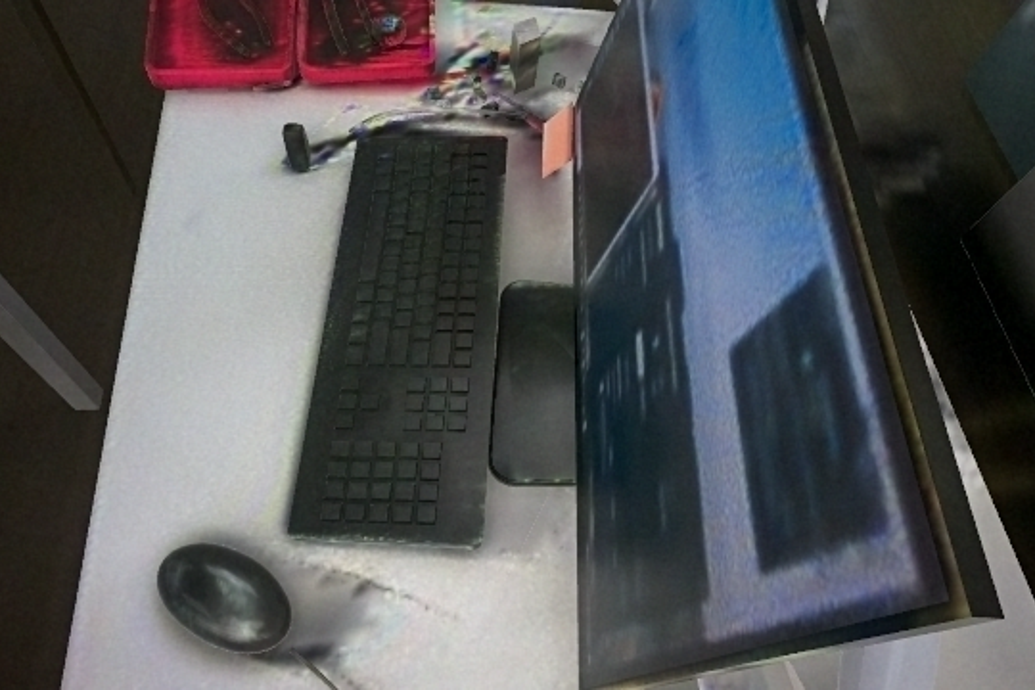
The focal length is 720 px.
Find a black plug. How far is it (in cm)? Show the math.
Location: (299, 158)
Edges: (291, 122), (302, 168)
Apparent span = √((302 - 291)² + (168 - 122)²) = 47 px
Physical span ≈ 4.7 cm
Distance from the camera = focal length × physical span / apparent span = 720 × 4.7 / 47 = 72.0 cm
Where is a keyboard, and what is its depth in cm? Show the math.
Location: (426, 330)
Edges: (322, 333), (494, 344)
Apparent span = √((494 - 322)² + (344 - 333)²) = 172 px
Physical span ≈ 15.6 cm
Distance from the camera = focal length × physical span / apparent span = 720 × 15.6 / 172 = 65.3 cm
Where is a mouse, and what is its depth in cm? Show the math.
Location: (227, 614)
Edges: (176, 549), (273, 646)
Apparent span = √((273 - 176)² + (646 - 549)²) = 137 px
Physical span ≈ 9.9 cm
Distance from the camera = focal length × physical span / apparent span = 720 × 9.9 / 137 = 52.0 cm
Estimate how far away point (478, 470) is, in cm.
59.9
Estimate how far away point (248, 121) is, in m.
0.762
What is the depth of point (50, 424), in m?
1.260
